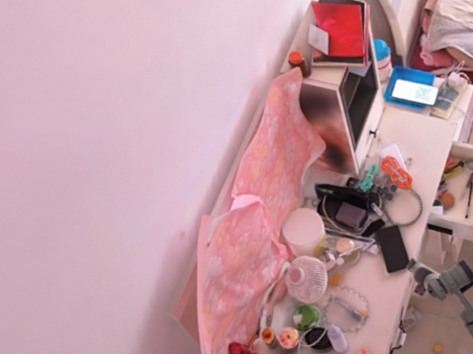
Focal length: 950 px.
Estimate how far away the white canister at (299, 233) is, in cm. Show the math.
Physical size ≈ 13.1 cm
Opposite edges: (283, 233), (326, 233)
Apparent size = 326 - 283 = 43 px
Depth = focal length × physical size / apparent size = 950 × 13.1 / 43 = 289.4 cm
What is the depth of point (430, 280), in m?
2.38
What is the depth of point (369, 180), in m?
2.91
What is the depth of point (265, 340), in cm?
263.1
